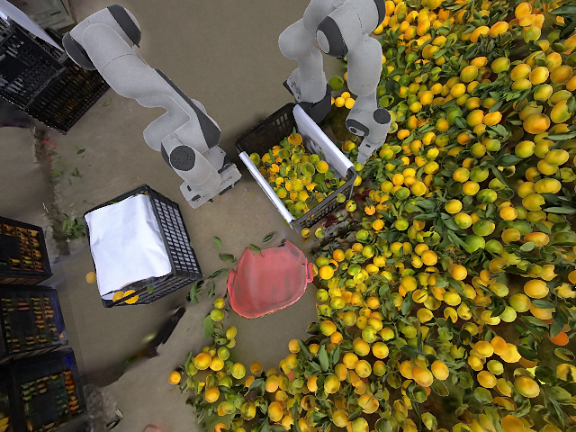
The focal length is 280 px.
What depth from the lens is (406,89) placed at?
140.9 centimetres

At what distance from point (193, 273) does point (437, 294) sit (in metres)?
1.074

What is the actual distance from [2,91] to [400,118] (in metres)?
2.011

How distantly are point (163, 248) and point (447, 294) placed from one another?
45.64 inches

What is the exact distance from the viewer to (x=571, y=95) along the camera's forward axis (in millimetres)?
894

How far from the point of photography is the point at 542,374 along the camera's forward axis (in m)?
0.918

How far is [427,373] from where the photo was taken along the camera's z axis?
3.085 ft

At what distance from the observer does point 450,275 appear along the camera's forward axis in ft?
3.427

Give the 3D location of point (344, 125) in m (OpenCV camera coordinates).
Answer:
(0.309, -0.497, 1.519)

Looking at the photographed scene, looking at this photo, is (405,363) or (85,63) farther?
(405,363)

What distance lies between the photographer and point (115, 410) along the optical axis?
1.313 m

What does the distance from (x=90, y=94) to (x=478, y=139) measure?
2.197m

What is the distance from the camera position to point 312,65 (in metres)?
1.191

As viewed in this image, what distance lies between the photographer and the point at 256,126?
1292mm

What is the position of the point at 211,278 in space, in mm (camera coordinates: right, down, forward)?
(-393, 323, 1429)

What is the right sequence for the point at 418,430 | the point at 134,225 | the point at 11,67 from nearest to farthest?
the point at 418,430
the point at 134,225
the point at 11,67

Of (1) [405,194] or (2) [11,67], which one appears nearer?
(1) [405,194]
